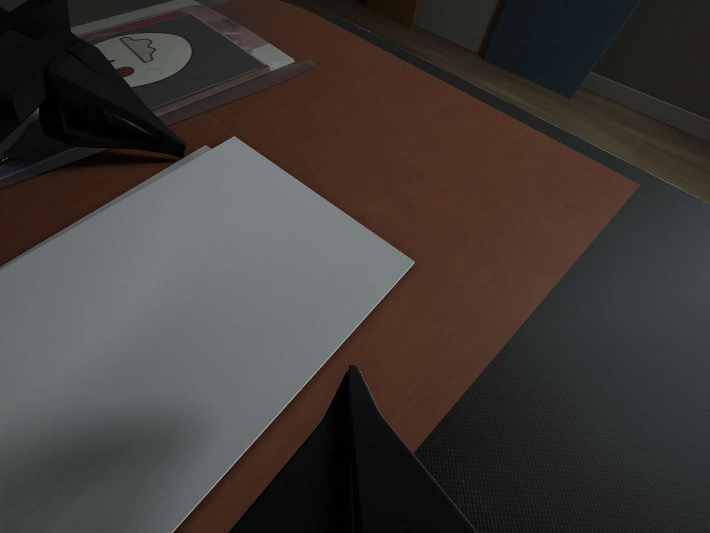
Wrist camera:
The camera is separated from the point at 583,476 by 14 centimeters.
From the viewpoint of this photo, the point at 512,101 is 155 centimeters away.
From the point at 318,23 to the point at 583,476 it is 53 centimeters.
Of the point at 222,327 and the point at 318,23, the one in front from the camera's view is the point at 222,327.
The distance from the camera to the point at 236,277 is 18 centimeters.
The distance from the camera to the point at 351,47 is 35 centimeters.
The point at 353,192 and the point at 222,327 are 14 centimeters apart.
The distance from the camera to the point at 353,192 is 23 centimeters.
